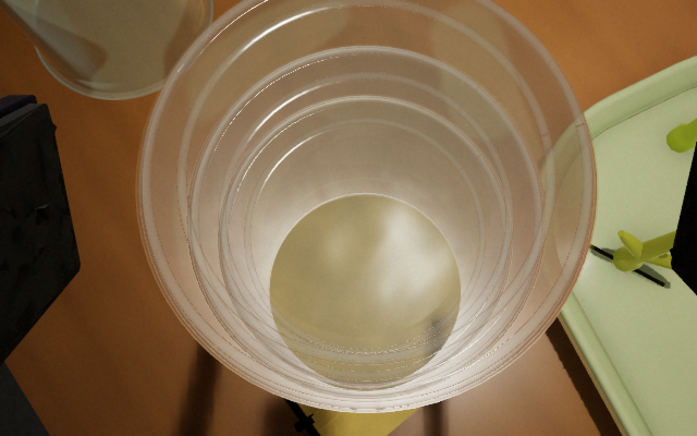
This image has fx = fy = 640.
Seen from the gripper's frame, the fingertips reach the spot at pixel column 607, row 254 by moving 11 centimeters right, 9 centimeters down and 17 centimeters forward.
The TCP must translate sideways to align with the spot at pixel column 602, row 138, by 11 centimeters right.
For alignment with the spot at pixel column 681, row 99, the direction of travel is right.
The gripper's remaining advance to be level with the spot at pixel column 681, row 99 is 21 centimeters.
